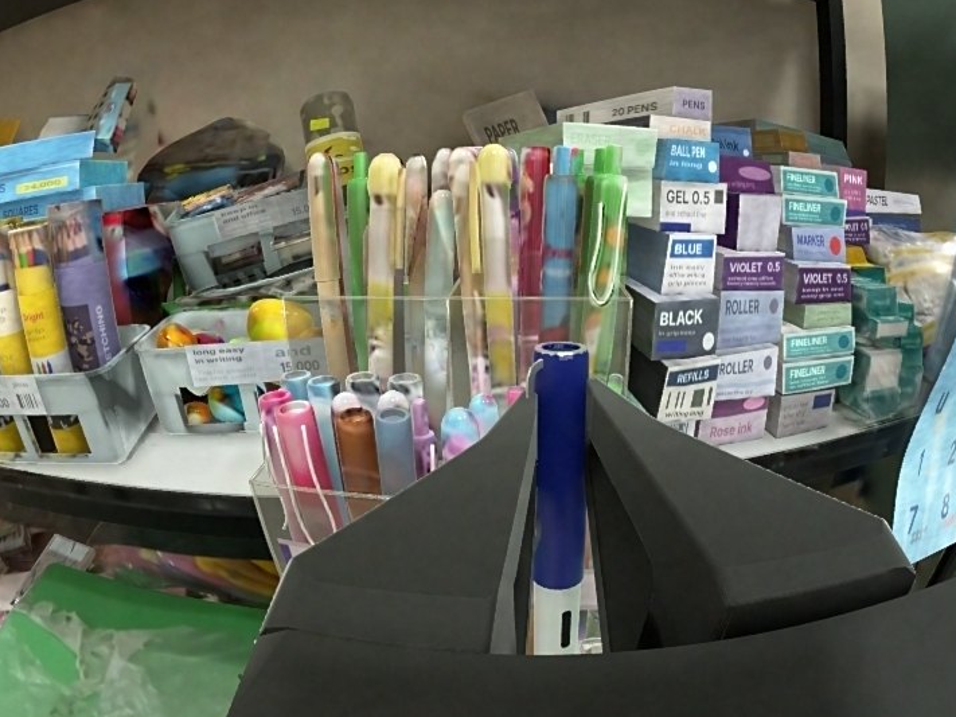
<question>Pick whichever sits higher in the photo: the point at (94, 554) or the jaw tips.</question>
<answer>In the photo, the jaw tips appear higher than the point at (94, 554).</answer>
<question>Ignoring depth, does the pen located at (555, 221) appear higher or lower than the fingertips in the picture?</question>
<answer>The pen located at (555, 221) is higher in the picture.</answer>
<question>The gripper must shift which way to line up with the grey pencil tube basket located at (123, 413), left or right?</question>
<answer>Easy: left.</answer>
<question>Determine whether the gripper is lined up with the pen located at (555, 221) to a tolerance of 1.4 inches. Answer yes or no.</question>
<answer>Yes</answer>
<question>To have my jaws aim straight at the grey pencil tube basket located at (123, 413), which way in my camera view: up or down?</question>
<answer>That's a move down.</answer>
